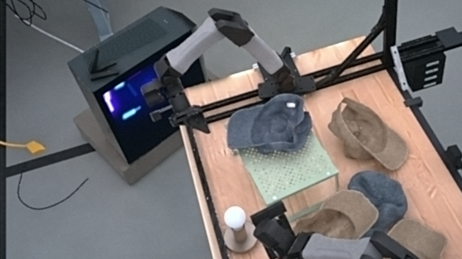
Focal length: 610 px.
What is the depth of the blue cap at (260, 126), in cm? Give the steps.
Physical size: about 25.8 cm
Opposite edges: (227, 130), (311, 120)
Apparent size = sqrt((311 - 227)^2 + (130 - 120)^2) = 85 px
Depth = focal length * physical size / apparent size = 610 * 25.8 / 85 = 185.2 cm
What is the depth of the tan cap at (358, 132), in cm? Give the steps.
Physical size: about 26.3 cm
Opposite edges: (334, 110), (396, 168)
Apparent size = sqrt((396 - 334)^2 + (168 - 110)^2) = 85 px
Depth = focal length * physical size / apparent size = 610 * 26.3 / 85 = 188.7 cm
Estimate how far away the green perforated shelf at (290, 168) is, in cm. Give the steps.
Physical size: about 23.6 cm
Opposite edges: (251, 178), (330, 159)
Apparent size = sqrt((330 - 251)^2 + (178 - 159)^2) = 81 px
Depth = focal length * physical size / apparent size = 610 * 23.6 / 81 = 177.7 cm
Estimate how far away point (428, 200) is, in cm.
182.1
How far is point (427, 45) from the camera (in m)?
2.229
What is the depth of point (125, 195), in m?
2.981
